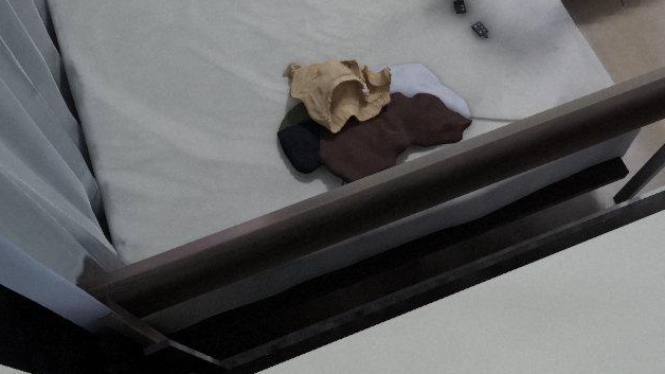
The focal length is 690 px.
(1) The black clothing near column 305, row 142 vs point column 360, row 298: is the first one farther from the camera? True or false?
Solution: false
(2) Guess how far the tan shorts near column 320, row 87 is from the lens.
Solution: 1.83 m
(3) Compute the norm of the vector from the black clothing near column 305, row 142 to point column 486, row 253.
Solution: 0.75 m
(4) How far does the camera sit from point column 23, row 359?
Solution: 1.37 m
